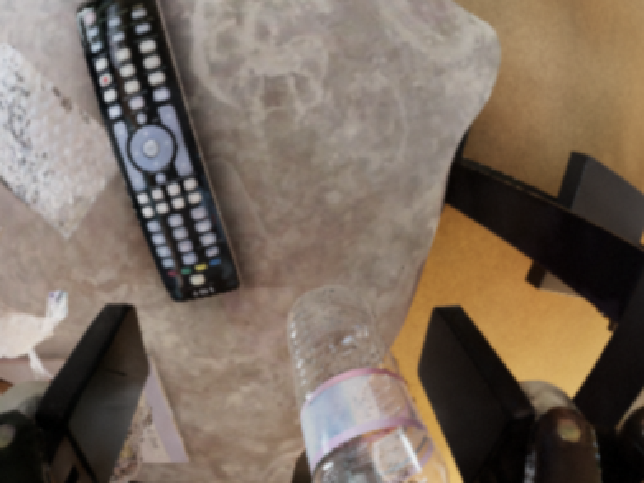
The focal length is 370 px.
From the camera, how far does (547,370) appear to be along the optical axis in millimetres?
1272

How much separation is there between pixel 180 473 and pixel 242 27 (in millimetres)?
425

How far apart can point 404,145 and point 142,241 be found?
7.40 inches

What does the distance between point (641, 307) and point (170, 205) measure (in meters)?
0.40

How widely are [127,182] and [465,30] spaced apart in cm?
24.1

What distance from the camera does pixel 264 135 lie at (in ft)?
0.72

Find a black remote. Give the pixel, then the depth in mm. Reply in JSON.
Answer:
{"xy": [188, 208], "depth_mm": 199}

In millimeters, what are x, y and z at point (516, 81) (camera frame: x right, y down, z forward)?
(503, -397, 795)

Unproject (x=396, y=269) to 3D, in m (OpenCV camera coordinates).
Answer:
(0.056, 0.021, 0.275)

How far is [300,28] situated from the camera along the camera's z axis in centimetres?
19.8

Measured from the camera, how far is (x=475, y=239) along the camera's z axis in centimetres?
94.1

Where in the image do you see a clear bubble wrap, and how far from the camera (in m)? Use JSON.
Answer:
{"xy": [55, 183], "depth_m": 0.191}

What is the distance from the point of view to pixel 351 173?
24.0 cm

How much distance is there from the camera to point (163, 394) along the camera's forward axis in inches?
10.86

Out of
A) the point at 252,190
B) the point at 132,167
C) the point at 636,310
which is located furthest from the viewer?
the point at 636,310

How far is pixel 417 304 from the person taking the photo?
3.223ft

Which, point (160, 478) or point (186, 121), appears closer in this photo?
point (186, 121)

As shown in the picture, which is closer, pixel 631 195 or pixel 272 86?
pixel 272 86

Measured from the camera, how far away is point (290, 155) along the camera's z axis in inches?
8.96
